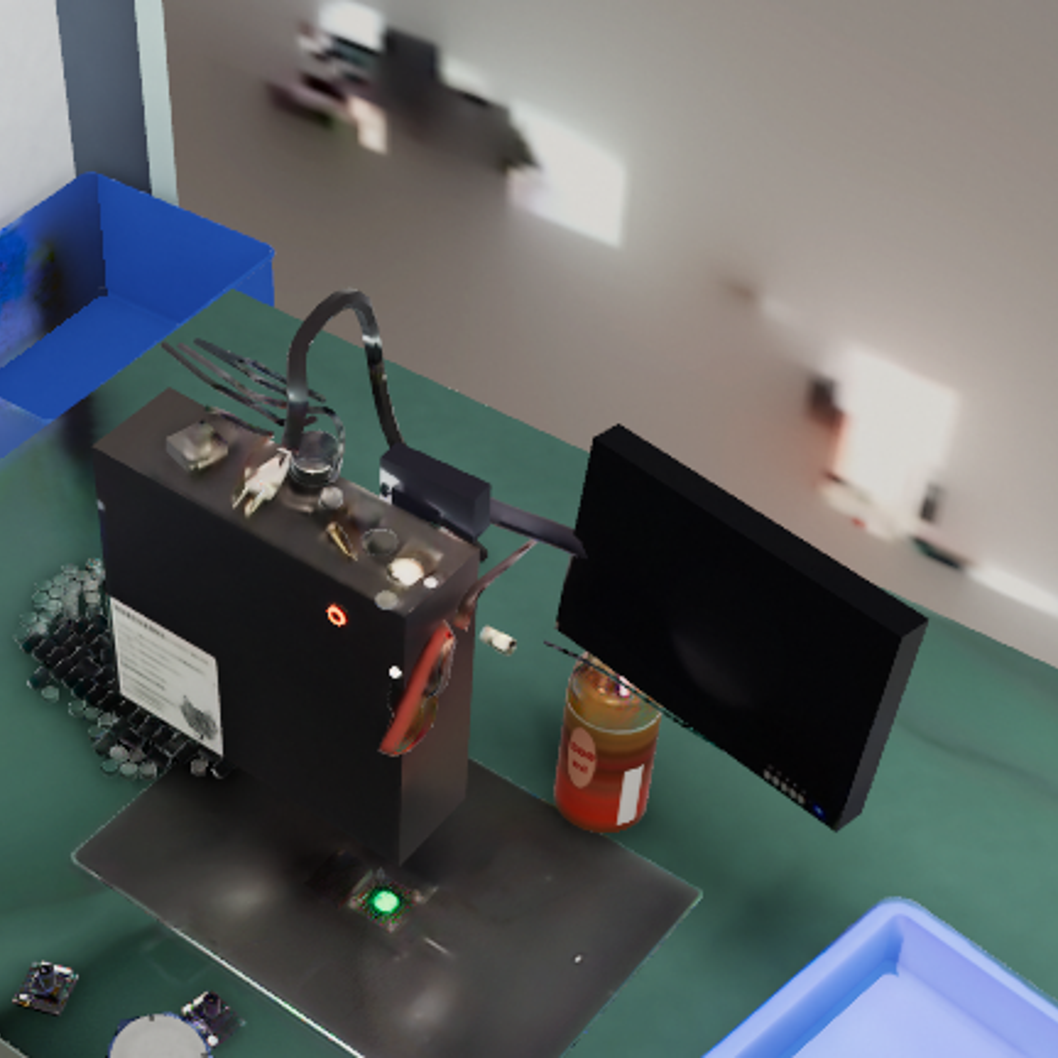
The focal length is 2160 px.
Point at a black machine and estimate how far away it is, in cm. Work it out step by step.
Position in the image: (214, 630)
Edges: (95, 496), (470, 727)
Apparent span = √((470 − 95)² + (727 − 496)²) = 440 px
Real span ≈ 30.5 cm
Depth = focal length × real span ÷ apparent span = 2160 × 30.5 ÷ 440 = 149.7 cm
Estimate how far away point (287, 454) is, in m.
1.450
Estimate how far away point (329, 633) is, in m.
1.412
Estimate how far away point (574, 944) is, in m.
1.598
